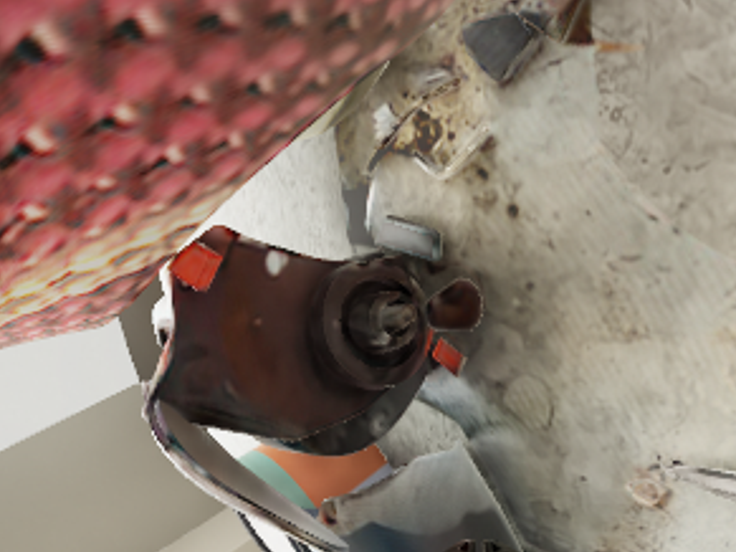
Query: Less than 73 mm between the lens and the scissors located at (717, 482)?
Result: No.
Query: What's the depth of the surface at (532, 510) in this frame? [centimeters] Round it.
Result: Around 21 cm.
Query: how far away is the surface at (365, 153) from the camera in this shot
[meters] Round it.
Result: Around 0.22 m.
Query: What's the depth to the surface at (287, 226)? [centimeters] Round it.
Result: Around 28 cm.
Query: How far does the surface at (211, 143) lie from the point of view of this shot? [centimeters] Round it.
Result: Around 7 cm.
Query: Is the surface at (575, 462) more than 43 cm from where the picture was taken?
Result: No.
